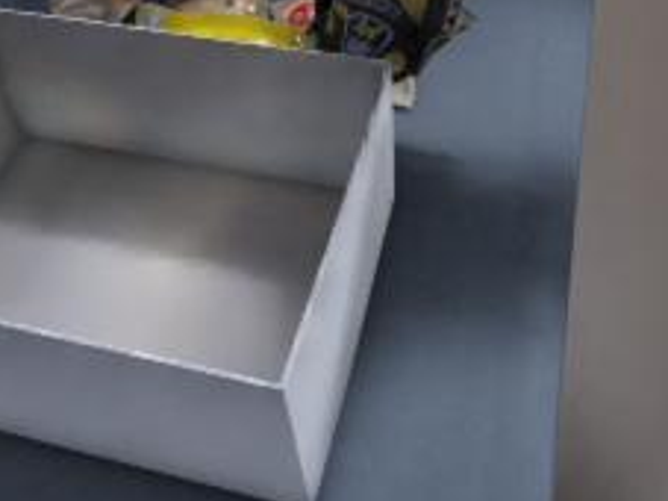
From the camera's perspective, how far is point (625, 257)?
118.3 cm

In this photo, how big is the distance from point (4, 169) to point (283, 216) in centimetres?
21.4

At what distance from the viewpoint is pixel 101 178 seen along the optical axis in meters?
0.564

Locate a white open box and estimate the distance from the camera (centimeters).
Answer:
(166, 316), 49.4 centimeters

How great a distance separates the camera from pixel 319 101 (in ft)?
1.572

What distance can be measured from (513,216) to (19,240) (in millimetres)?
330

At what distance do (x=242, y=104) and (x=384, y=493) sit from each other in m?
0.245

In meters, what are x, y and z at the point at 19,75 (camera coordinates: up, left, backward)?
(0.122, 0.218, -0.541)

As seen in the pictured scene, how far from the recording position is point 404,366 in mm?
466

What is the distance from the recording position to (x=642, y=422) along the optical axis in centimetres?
103.9

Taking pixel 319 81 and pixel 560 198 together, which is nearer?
pixel 319 81

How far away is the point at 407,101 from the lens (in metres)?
0.585

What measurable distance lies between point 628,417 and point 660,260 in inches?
10.20

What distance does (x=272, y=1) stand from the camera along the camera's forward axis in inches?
26.62

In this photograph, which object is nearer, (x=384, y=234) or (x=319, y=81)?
(x=319, y=81)

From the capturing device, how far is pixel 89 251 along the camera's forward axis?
0.527 m

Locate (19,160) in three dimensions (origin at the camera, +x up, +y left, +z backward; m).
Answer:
(0.067, 0.231, -0.580)

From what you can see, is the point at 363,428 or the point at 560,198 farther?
the point at 560,198
